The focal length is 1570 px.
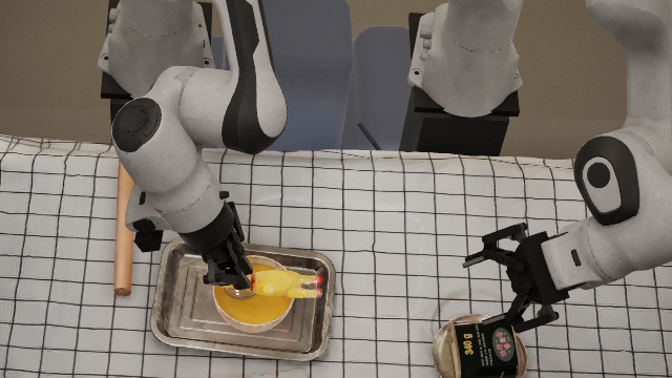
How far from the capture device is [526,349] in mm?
2290

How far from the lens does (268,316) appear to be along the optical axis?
7.319 feet

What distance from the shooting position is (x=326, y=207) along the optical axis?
2404mm

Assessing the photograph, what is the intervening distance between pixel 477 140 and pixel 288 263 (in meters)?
0.436

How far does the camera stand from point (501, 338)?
223.6 cm

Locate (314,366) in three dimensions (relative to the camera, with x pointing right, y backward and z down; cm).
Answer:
(-3.1, -223.9, 25.3)

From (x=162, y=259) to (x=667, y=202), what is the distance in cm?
76.5

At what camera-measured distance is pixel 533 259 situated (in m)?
1.987

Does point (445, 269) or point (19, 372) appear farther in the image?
point (445, 269)

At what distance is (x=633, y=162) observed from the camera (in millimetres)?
1934

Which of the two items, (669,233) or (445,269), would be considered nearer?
(669,233)

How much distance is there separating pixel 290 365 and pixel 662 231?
0.595m

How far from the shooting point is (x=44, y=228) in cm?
233.5

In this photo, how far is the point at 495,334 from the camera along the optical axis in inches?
88.19

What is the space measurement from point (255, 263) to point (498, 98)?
0.518 metres

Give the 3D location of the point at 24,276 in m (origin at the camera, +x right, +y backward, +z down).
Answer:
(-0.452, -2.283, 0.127)

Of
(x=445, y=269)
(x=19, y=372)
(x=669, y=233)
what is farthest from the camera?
(x=445, y=269)
